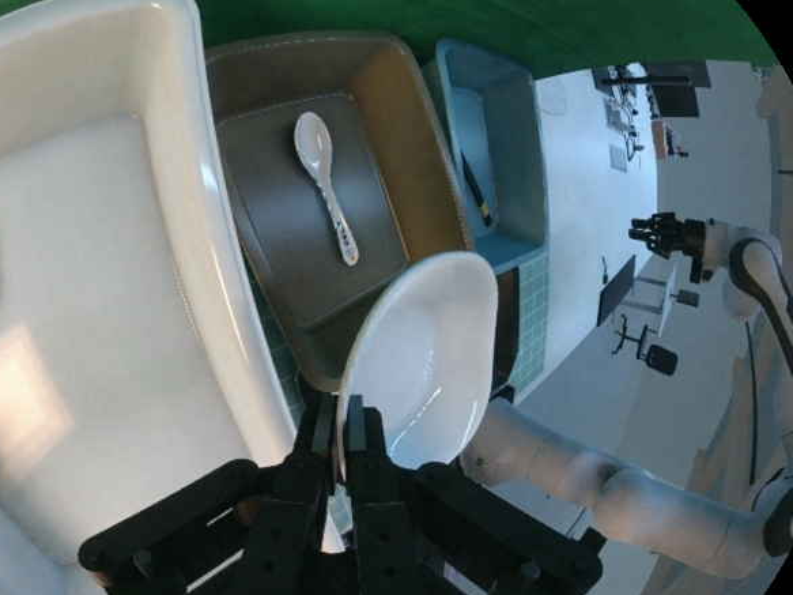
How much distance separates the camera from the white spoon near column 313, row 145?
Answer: 31.8 centimetres
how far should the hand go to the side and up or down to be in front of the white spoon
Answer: left 4.0 centimetres, up 15.0 centimetres
